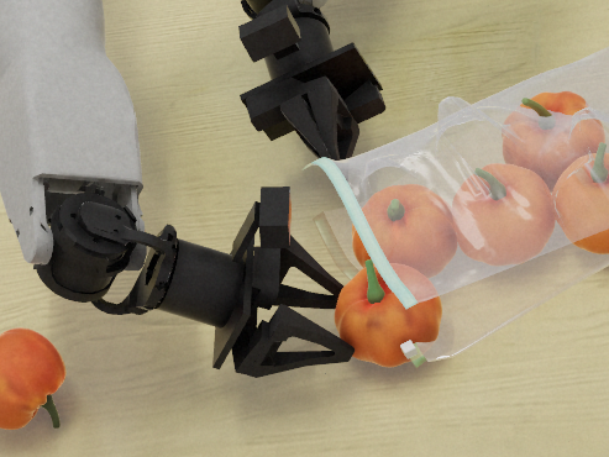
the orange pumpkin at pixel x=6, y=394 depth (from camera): 8 feet
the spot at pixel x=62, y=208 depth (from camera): 8 feet
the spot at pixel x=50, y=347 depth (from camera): 8 feet
